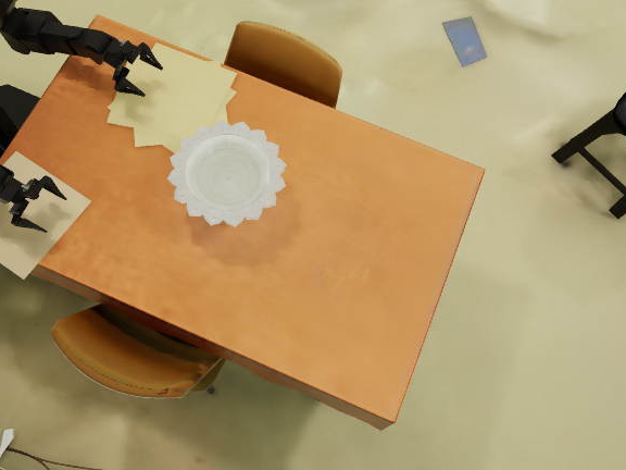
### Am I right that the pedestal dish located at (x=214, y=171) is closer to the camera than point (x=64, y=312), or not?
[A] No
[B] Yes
B

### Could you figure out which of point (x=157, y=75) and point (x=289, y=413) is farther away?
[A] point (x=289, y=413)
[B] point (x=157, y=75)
A

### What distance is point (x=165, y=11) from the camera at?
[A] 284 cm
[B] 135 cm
A

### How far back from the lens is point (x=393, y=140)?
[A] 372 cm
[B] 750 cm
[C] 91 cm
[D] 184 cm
D

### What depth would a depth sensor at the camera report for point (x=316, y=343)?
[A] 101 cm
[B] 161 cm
B

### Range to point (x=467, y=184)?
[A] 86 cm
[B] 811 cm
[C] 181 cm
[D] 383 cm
C

